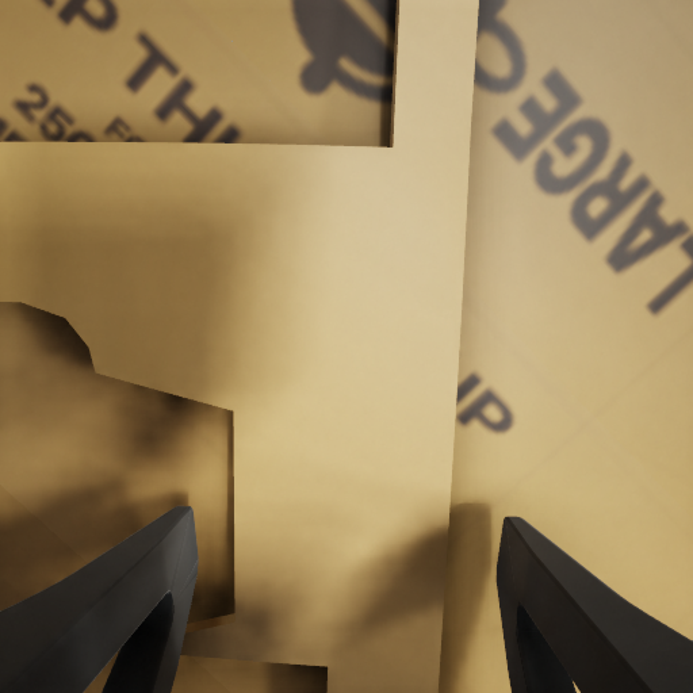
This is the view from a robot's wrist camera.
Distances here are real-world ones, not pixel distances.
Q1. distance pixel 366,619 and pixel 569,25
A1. About 109 mm

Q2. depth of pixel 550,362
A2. About 116 mm

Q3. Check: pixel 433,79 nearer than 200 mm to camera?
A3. Yes

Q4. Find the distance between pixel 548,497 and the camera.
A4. About 120 mm

